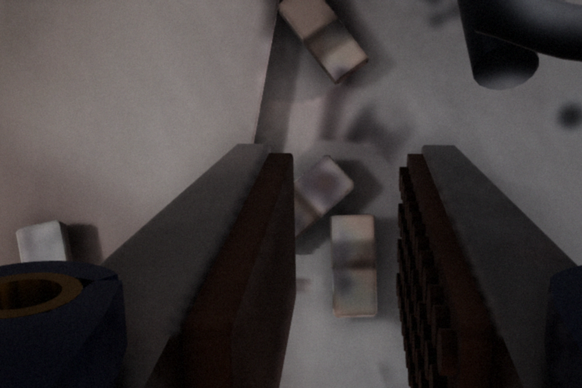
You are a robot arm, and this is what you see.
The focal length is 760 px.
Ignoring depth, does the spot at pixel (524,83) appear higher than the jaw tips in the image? Yes.
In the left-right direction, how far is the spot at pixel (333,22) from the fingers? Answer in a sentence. Relative to the jaws, the side-to-side position of the spot at pixel (333,22) is 0.2 centimeters left.
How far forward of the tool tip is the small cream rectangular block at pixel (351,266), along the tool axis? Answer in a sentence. Depth-wise, along the approach, the small cream rectangular block at pixel (351,266) lies in front of the fingers by 1.1 centimeters.
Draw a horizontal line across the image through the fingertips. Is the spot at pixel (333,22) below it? No.
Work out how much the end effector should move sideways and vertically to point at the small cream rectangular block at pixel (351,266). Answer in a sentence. In the plane normal to the approach direction, the tool must move to align with the small cream rectangular block at pixel (351,266) by 0.1 centimeters right and 0.9 centimeters down.
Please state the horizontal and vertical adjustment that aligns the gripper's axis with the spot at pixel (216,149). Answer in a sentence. Getting the TCP in line with the spot at pixel (216,149) takes 2.0 centimeters left and 0.7 centimeters up.
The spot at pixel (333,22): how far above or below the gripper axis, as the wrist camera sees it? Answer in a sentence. According to the wrist camera, the spot at pixel (333,22) sits relative to the claw's center line at 2.5 centimeters up.
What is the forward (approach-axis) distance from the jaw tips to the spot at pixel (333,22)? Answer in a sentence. The fingertips would draw even with the spot at pixel (333,22) after a forward move of 2.8 centimeters.
